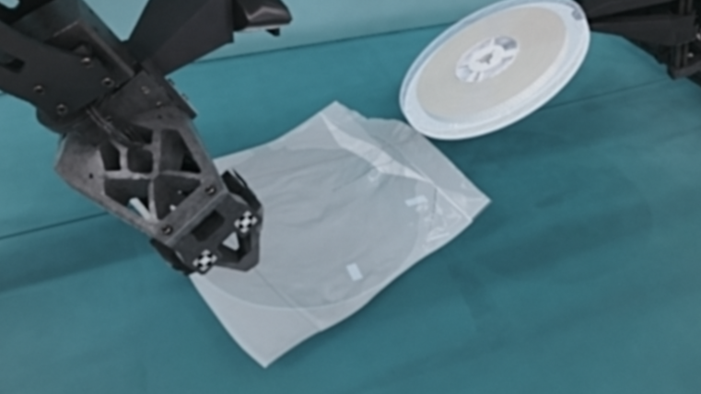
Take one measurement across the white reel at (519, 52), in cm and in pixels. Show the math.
Actual size ~ 17.5 cm
Opposite edges: (406, 117), (584, 15)
Apparent size = sqrt((584 - 406)**2 + (117 - 15)**2) = 205 px
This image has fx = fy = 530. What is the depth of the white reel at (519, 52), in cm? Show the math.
Depth = focal length * actual size / apparent size = 530 * 17.5 / 205 = 45.2 cm
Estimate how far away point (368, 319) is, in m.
0.375
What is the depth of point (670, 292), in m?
0.408
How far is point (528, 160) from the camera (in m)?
0.517
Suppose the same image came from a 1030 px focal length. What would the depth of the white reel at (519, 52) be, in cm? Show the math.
Depth = focal length * actual size / apparent size = 1030 * 17.5 / 205 = 87.9 cm
